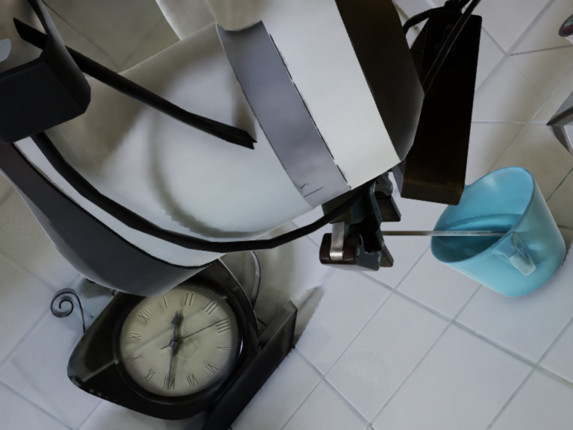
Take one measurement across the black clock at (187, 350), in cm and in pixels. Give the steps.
Real span ≈ 24.5 cm
Opposite edges: (67, 374), (294, 329)
Span in the image = √((294 - 67)² + (374 - 329)²) = 231 px
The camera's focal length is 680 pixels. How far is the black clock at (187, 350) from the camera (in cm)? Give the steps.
Depth = focal length × real span / span in the image = 680 × 24.5 / 231 = 72.1 cm
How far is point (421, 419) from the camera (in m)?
0.53
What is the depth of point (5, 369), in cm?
73.3
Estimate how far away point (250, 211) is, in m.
0.29
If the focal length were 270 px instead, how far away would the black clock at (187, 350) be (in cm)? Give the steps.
Depth = focal length × real span / span in the image = 270 × 24.5 / 231 = 28.6 cm
